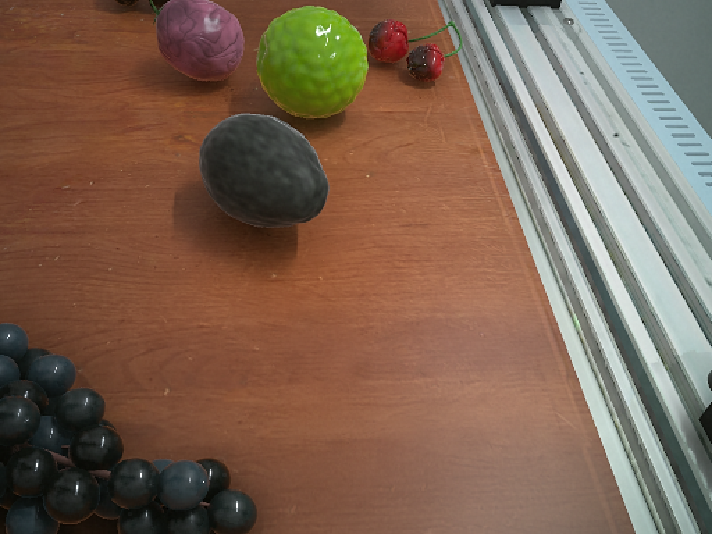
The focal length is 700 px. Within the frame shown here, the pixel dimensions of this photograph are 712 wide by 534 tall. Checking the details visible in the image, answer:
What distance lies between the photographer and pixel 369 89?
51.0cm

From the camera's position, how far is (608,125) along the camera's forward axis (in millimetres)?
496

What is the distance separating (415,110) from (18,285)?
282 millimetres

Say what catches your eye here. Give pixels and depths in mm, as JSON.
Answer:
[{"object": "pink round produce", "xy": [216, 32], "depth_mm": 463}, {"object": "green round fruit", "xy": [296, 57], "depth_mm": 426}, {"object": "dark avocado", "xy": [241, 163], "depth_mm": 353}]

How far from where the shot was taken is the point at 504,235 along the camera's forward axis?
0.406 meters

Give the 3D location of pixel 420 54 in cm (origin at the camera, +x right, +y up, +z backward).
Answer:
(4.7, 15.4, -50.6)

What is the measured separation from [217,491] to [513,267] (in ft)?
0.667

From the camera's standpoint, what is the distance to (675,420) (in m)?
0.323

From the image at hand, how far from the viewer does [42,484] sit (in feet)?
0.827

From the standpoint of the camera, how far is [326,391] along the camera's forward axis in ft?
1.056

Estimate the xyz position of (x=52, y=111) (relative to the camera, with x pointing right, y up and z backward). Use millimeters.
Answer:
(-203, 103, -465)

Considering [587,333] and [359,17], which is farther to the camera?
[359,17]

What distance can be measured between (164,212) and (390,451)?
0.640 ft

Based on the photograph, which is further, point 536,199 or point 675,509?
point 536,199

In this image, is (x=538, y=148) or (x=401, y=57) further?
(x=401, y=57)

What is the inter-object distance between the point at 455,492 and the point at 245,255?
170mm

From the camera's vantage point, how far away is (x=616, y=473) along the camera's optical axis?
31.5 cm

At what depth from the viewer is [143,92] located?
488mm
